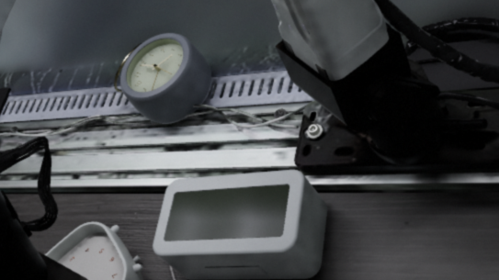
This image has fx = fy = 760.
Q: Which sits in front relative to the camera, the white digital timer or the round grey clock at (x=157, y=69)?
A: The white digital timer is in front.
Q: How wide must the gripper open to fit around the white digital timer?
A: My estimate is 9 centimeters.
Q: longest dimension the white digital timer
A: 14 centimeters, roughly.
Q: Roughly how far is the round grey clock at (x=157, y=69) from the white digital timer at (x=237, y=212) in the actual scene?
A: Around 22 centimeters.
